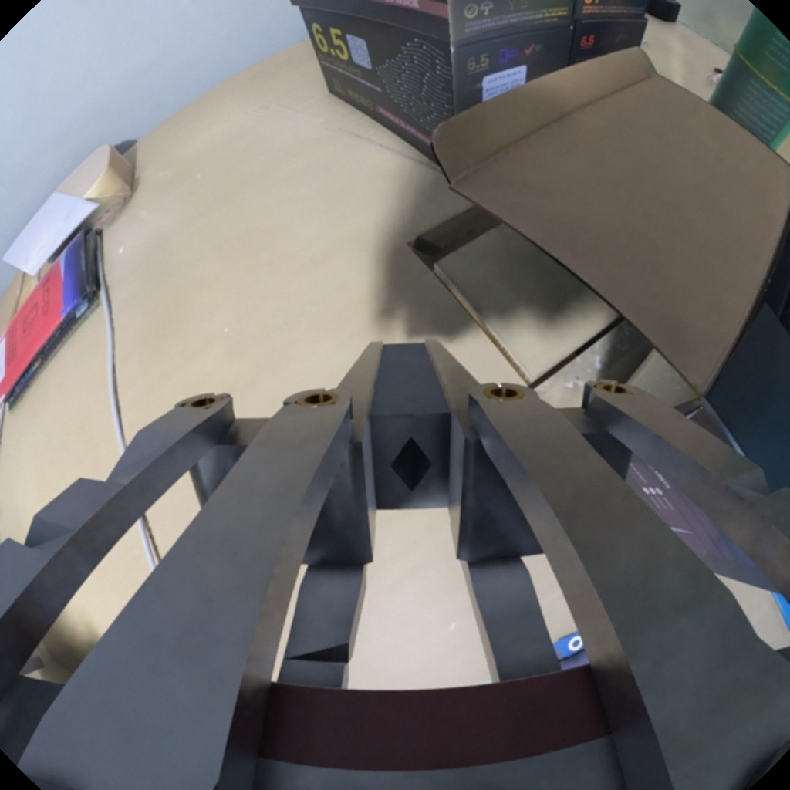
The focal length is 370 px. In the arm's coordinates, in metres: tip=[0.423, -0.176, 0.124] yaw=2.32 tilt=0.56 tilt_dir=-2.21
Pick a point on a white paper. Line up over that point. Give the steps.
White paper: pixel (68, 207)
Where the gripper would land: (418, 406)
Gap right in the picture ≈ -0.309 m
Gap up in the picture ≈ 0.192 m
Picture right, in the arm's axes = (cos(yaw), sin(yaw)) = (cos(2.32), sin(2.32)) = (-0.681, 0.732)
Picture up, in the arm's axes = (-sin(yaw), cos(yaw)) = (-0.732, -0.681)
Move = gap right × picture right + gap up × picture up = -0.309 × (-0.681, 0.732) + 0.192 × (-0.732, -0.681) = (0.070, -0.357) m
Goal = tip + move = (0.423, -0.176) + (0.070, -0.357) = (0.493, -0.533) m
Length of the move = √(0.070² + (-0.357)²) = 0.364 m
Lined up before moving (within 0.02 m)? 0.364 ≥ 0.02, so no
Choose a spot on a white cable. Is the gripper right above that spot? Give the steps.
White cable: pixel (110, 334)
Where the gripper would land: (418, 406)
Gap right in the picture ≈ -0.223 m
Gap up in the picture ≈ 0.063 m
Picture right, in the arm's axes = (cos(yaw), sin(yaw)) = (cos(2.32), sin(2.32)) = (-0.681, 0.732)
Picture up, in the arm's axes = (-sin(yaw), cos(yaw)) = (-0.732, -0.681)
Move = gap right × picture right + gap up × picture up = -0.223 × (-0.681, 0.732) + 0.063 × (-0.732, -0.681) = (0.106, -0.206) m
Goal = tip + move = (0.423, -0.176) + (0.106, -0.206) = (0.529, -0.382) m
Length of the move = √(0.106² + (-0.206)²) = 0.232 m
Lined up (within 0.02 m)? 0.232 ≥ 0.02, so no
